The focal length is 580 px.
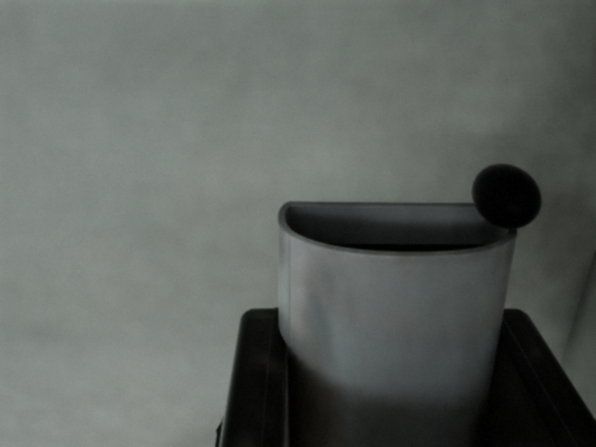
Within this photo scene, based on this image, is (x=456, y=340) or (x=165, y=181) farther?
(x=165, y=181)

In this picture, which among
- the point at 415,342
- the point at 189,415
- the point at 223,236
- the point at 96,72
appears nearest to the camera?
the point at 415,342

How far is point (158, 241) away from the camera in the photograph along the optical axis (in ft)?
0.549

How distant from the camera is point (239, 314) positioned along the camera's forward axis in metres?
0.179

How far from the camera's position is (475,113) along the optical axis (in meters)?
0.156

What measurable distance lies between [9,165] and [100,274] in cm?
3.9

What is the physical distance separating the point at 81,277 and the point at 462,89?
119 millimetres

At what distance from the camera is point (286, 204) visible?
0.072 m

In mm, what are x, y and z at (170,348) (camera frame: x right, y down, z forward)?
(-40, 39, 183)

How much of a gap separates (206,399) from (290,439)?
0.123 m

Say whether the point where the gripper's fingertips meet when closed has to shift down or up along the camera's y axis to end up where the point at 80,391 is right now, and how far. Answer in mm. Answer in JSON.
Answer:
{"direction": "down", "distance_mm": 34}

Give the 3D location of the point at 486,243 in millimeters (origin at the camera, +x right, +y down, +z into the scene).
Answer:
(24, 3, 74)

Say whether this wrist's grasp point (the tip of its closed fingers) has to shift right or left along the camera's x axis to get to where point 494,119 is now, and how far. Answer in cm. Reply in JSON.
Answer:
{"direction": "right", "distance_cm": 4.1}

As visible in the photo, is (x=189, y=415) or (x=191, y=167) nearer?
(x=191, y=167)

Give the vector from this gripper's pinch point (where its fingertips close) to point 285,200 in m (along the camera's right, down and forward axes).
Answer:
(-0.015, -0.026, 0.080)

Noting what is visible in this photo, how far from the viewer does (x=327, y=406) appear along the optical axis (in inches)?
2.72

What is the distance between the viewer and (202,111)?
153 mm

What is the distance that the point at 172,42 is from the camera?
145 mm

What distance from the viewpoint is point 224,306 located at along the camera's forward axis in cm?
17.7

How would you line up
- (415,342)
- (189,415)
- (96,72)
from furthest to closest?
(189,415)
(96,72)
(415,342)

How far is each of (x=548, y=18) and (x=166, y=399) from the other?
0.518 ft

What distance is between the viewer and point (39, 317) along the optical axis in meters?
0.176

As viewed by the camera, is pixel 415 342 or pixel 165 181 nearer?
pixel 415 342

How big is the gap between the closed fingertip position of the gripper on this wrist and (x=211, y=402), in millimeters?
121

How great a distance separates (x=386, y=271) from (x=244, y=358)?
20mm

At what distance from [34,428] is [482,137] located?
16.8 cm

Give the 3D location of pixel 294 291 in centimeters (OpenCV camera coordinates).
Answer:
(0.0, 0.8, 6.6)
